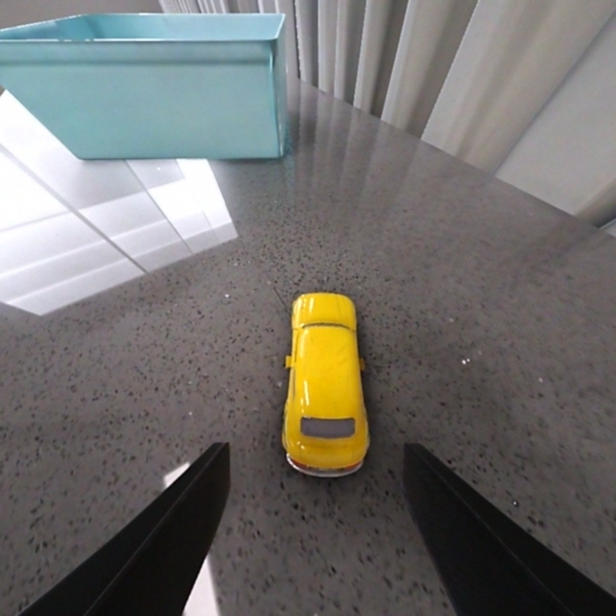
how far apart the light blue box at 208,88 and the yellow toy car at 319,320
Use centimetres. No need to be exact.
Roughly 29 cm in a straight line.
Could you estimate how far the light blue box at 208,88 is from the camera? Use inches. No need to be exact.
8 in or so.
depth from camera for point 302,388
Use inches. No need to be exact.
I'd say 3 in.
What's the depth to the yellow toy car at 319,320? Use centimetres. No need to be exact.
Depth: 12 cm.
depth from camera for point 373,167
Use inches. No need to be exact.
I'd say 10 in.
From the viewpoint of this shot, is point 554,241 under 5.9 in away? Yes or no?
no
